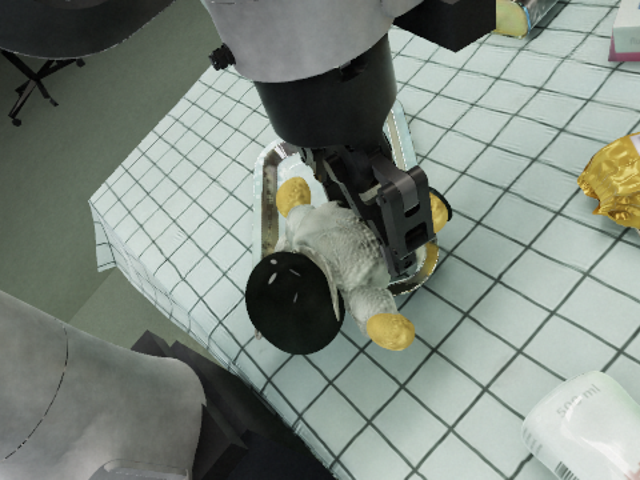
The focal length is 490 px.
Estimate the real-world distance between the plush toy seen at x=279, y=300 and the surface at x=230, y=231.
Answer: 9.9 inches
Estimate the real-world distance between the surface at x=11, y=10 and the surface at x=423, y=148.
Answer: 16.2 inches
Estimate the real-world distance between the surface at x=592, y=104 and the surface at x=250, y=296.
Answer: 13.4 inches
